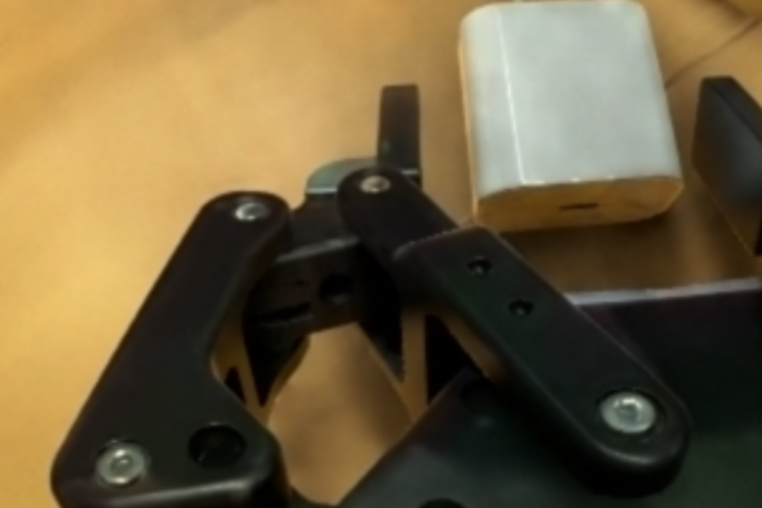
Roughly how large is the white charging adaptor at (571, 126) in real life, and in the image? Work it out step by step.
Physical span ≈ 4.8 cm
Edges: (559, 0), (581, 226)
Span in pixels = √((581 − 559)² + (226 − 0)²) = 227 px
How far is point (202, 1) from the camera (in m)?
0.19
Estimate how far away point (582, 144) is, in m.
0.15
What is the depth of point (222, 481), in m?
0.07
